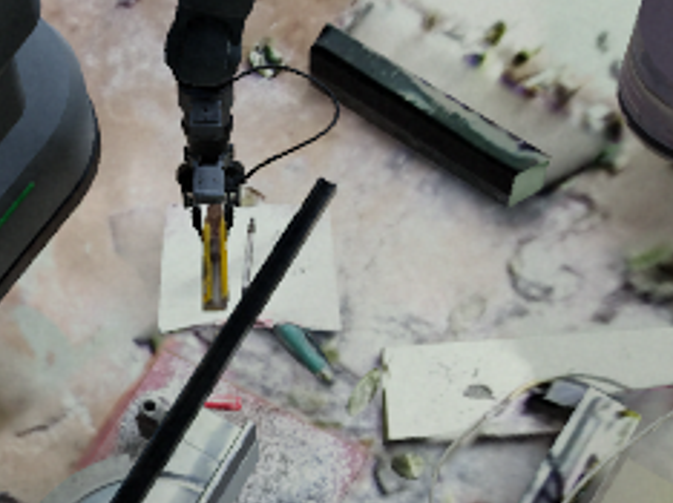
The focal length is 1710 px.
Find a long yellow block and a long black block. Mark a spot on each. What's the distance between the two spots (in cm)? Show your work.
Long yellow block: at (214, 297), depth ≈ 234.2 cm
Long black block: at (409, 96), depth ≈ 239.5 cm
Offset in the image plane ≈ 39.1 cm
Depth offset = 239.5 - 234.2 = 5.3 cm
Straight-line distance = sqrt(offset in the image plane^2 + depth offset^2) = sqrt(39.1^2 + 5.3^2) = 39.5 cm
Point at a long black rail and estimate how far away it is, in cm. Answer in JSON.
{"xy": [231, 337], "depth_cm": 221.3}
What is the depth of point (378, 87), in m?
2.402
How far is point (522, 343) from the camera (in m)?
2.327
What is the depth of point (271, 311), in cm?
237.1
